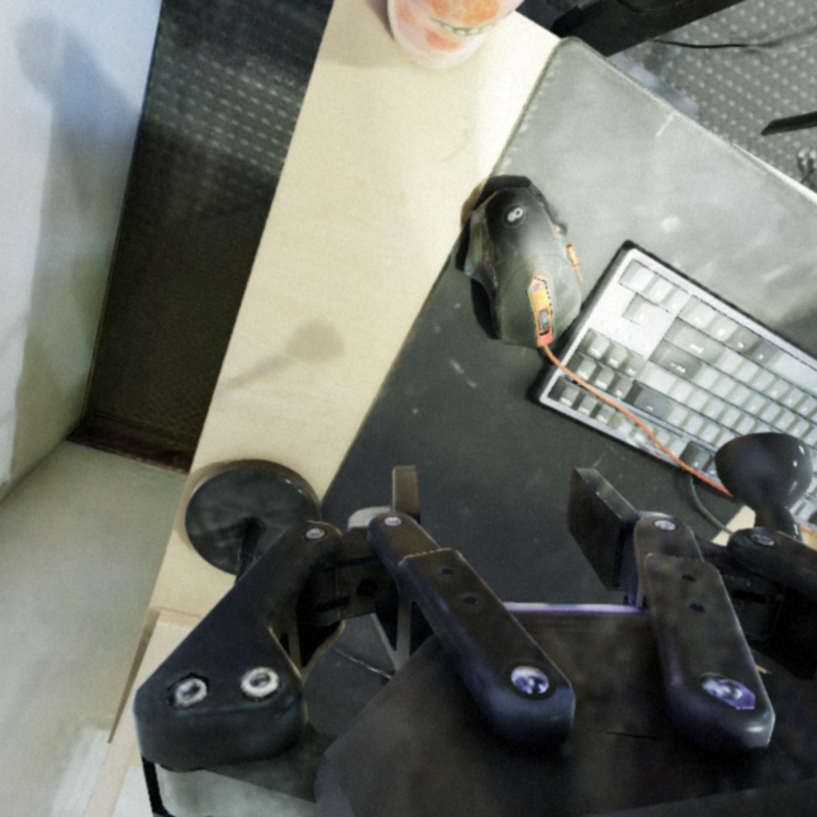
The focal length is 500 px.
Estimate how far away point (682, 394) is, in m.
0.415
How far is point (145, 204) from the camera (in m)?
1.042
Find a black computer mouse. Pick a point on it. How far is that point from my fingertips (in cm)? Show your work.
Where the fingertips would meet: pixel (491, 491), depth ≈ 16.9 cm
Black computer mouse: pixel (525, 255), depth ≈ 34.4 cm
Ahead = object depth - fingertip depth = 34.4 - 16.9 = 17.5 cm
Right of the fingertips ≈ 6.4 cm
Down from the fingertips ≈ -14.0 cm
Total distance = sqrt(ahead^2 + right^2 + down^2) = sqrt(17.5^2 + 6.4^2 + (-14.0)^2) = 23.3 cm
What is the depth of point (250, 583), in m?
0.097
